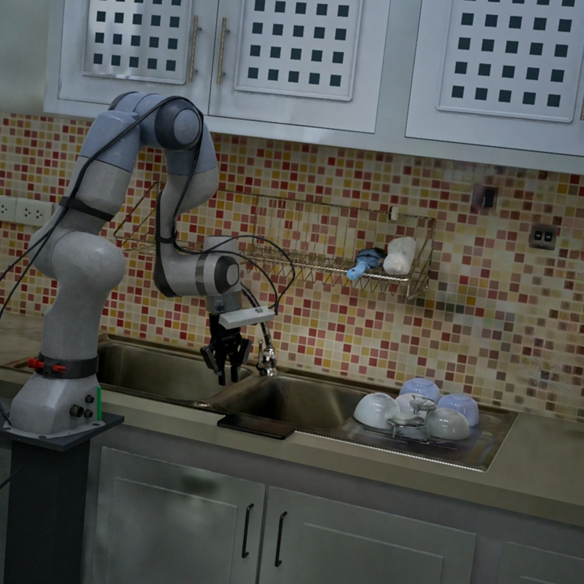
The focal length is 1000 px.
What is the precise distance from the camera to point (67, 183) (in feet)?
9.38

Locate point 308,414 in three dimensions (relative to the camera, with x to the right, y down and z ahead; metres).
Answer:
(0.042, 0.319, 2.586)

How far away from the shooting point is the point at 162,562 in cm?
221.1

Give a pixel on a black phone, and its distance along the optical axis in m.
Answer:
[230, 418], 2.137 m

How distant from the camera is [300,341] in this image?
2.67 meters

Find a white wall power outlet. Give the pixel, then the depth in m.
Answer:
(31, 213), 2.899 m

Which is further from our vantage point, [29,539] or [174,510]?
[174,510]

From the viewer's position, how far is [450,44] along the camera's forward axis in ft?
6.91

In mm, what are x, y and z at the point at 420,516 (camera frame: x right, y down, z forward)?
(257, 452, 2004)

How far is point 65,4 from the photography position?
2.43 m

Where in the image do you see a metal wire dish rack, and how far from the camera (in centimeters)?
(394, 215), 252.1 centimeters

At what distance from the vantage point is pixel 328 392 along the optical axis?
256.2 centimetres

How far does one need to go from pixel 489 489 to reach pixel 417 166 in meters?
0.91

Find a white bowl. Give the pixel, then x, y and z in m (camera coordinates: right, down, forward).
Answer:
[378, 412], at (0.196, 0.271, 2.250)

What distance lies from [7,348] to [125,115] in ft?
2.91

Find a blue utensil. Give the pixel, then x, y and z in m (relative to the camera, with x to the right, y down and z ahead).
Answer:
(376,258), at (0.207, -0.082, 2.448)

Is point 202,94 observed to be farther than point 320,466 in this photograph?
Yes

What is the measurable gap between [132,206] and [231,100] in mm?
615

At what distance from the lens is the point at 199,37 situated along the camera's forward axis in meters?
2.31

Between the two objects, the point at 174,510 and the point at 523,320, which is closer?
the point at 174,510

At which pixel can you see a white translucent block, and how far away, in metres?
[399, 262], 2.357 metres

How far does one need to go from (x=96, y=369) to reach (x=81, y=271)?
0.767 feet

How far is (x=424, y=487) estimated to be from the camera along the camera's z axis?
6.468 ft
